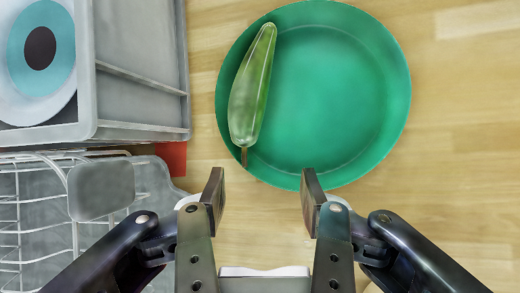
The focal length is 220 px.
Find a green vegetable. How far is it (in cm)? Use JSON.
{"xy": [242, 123], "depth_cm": 21.1}
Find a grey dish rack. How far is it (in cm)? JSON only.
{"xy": [101, 188], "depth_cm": 16.3}
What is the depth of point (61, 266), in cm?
27.7
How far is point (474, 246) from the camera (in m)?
0.199
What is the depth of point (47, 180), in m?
0.282
